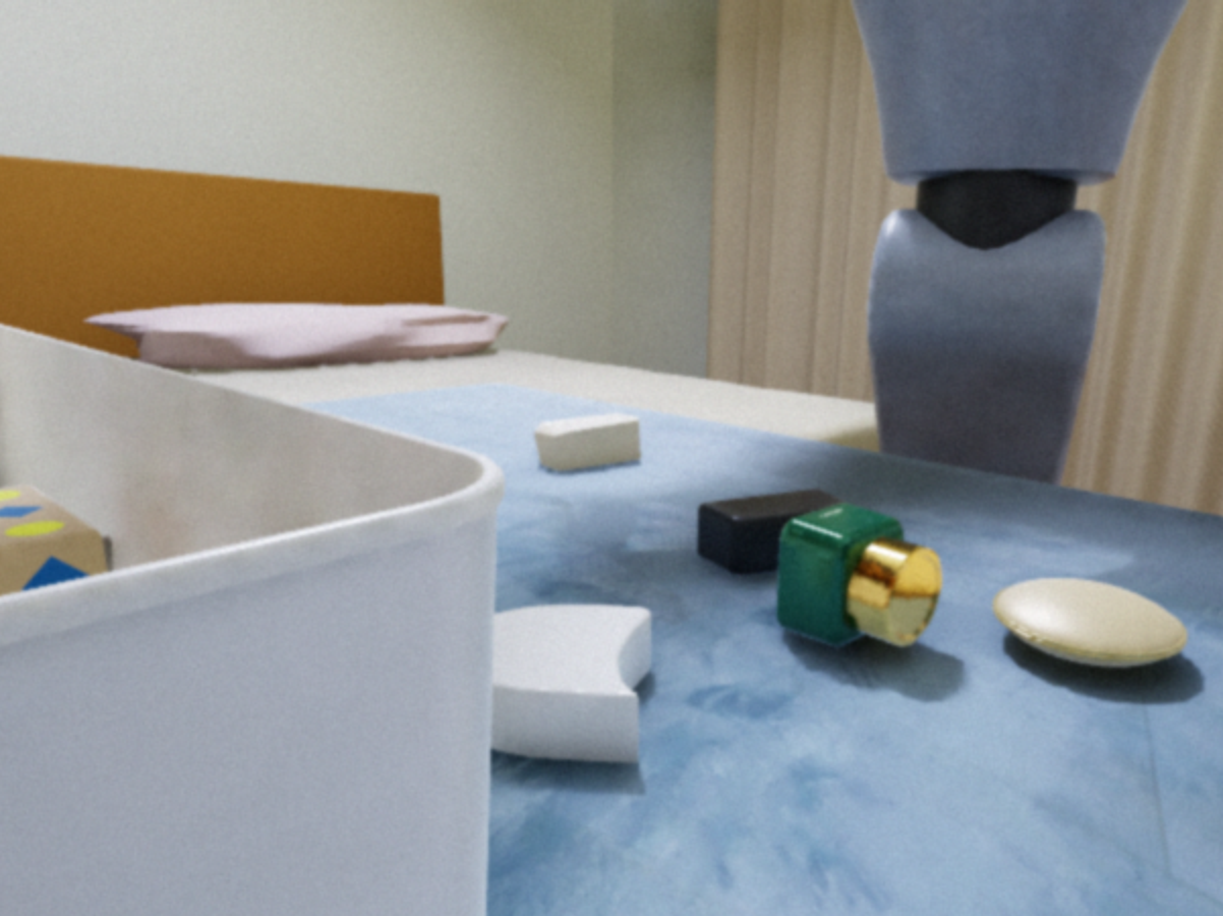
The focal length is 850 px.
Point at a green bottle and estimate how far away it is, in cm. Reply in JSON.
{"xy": [821, 570], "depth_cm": 26.2}
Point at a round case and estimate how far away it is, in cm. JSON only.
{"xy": [1067, 603], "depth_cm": 26.4}
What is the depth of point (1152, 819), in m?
0.190
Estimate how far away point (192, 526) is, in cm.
19.9
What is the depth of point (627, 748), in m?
0.205
